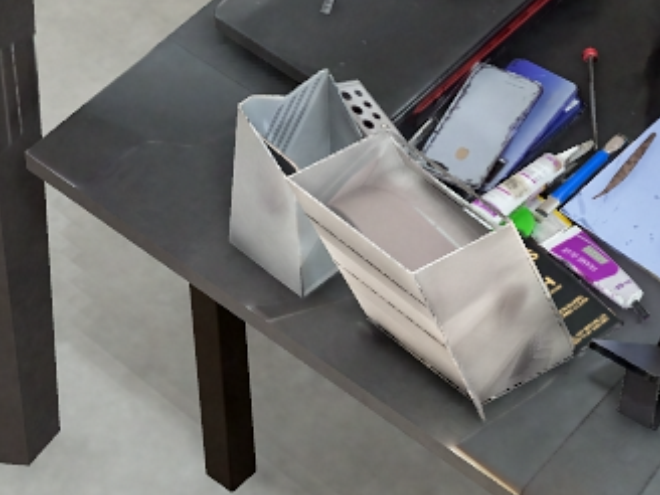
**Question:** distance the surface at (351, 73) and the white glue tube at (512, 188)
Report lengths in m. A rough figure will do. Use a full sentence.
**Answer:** Measured in 3D, the distance from the surface at (351, 73) to the white glue tube at (512, 188) is 0.2 metres.

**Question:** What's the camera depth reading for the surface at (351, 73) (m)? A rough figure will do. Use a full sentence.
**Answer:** The surface at (351, 73) appears at a camera distance of 4.6 metres.

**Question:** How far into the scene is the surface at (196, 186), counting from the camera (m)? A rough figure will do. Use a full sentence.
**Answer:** The camera is separated from the surface at (196, 186) by 4.6 metres.

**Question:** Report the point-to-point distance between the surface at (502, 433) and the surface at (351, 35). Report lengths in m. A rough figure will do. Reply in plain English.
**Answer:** Straight-line distance, the surface at (502, 433) to the surface at (351, 35): 0.5 metres.

